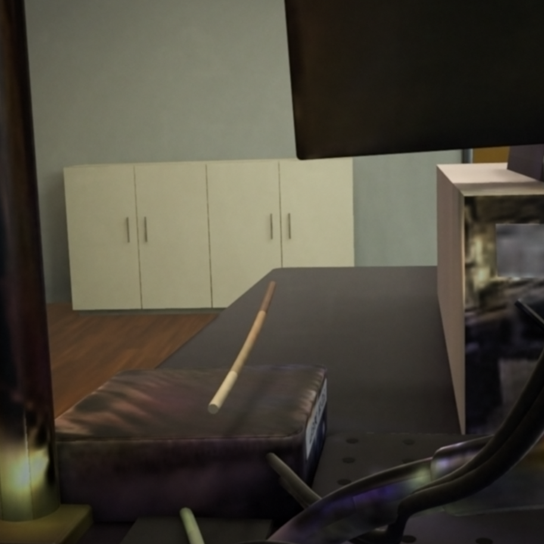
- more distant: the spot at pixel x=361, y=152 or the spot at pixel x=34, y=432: spot at pixel x=361, y=152
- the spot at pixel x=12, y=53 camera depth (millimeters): 326
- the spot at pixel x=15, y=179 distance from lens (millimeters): 331
